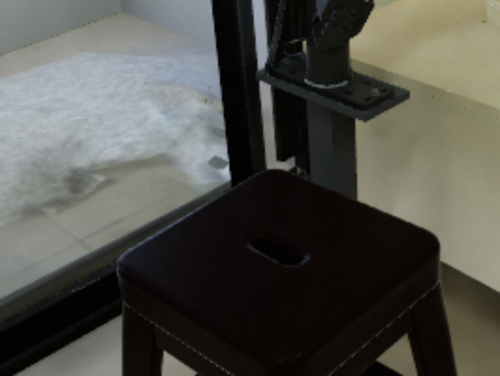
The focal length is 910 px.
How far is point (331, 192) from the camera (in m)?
1.106
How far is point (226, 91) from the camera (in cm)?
165.5
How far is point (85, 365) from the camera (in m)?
1.516
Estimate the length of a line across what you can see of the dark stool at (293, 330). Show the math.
Real size ≈ 37.2 cm
Edges: (122, 330), (448, 330)
Apparent size = 448 − 122 = 326 px
